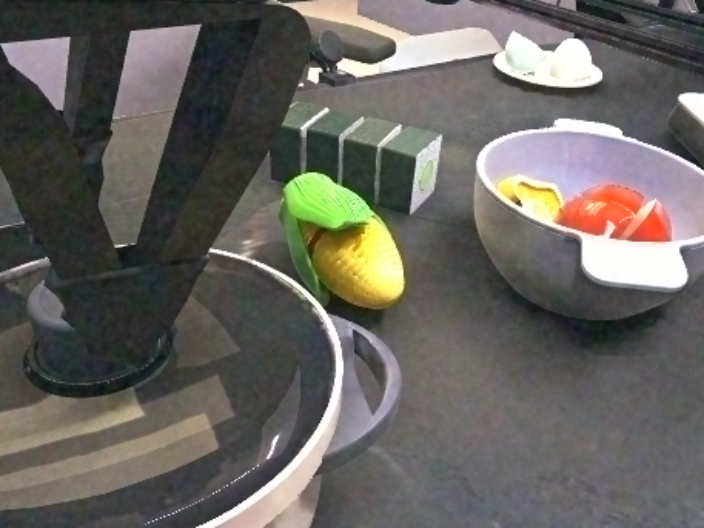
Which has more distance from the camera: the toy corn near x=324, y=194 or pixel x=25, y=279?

The toy corn near x=324, y=194.

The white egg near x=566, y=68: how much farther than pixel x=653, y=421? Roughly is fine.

~0.34 metres.

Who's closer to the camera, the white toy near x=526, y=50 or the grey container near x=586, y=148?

The grey container.

